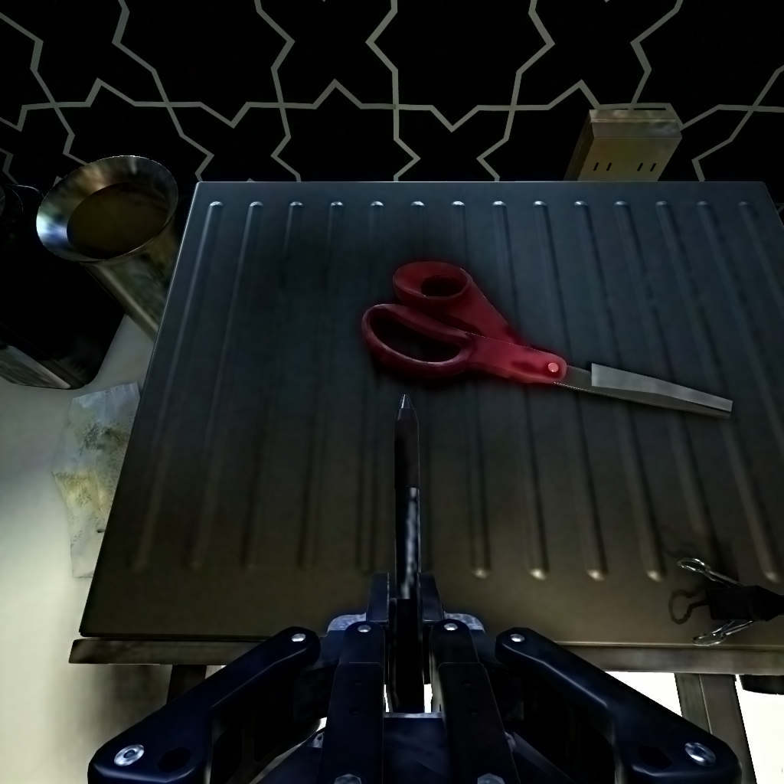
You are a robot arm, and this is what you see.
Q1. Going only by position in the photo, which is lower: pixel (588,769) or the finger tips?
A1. pixel (588,769)

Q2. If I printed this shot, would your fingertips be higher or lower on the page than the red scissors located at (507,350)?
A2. lower

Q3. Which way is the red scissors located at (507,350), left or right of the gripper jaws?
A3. right

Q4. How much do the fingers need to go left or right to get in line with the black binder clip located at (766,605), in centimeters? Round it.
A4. right 15

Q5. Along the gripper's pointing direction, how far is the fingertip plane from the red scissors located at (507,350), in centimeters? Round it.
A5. 9

